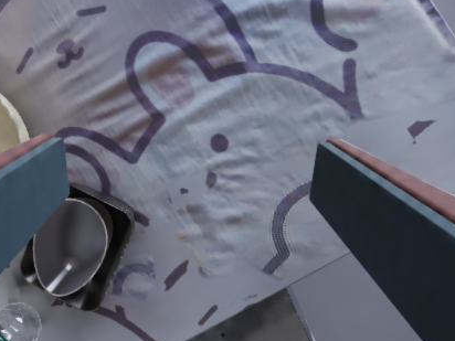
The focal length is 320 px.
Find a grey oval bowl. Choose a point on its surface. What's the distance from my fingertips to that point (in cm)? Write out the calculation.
Where the fingertips would meet: pixel (189, 156), depth ~ 11.2 cm
Grey oval bowl: pixel (83, 251), depth ~ 39.1 cm
Ahead = object depth - fingertip depth = 39.1 - 11.2 = 27.9 cm
Right of the fingertips ~ -12.6 cm
Down from the fingertips ~ 11.3 cm
Total distance = sqrt(ahead**2 + right**2 + down**2) = sqrt(27.9**2 + (-12.6)**2 + 11.3**2) = 32.6 cm
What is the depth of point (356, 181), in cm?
7.3
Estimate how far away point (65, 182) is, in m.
0.099
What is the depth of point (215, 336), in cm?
76.1
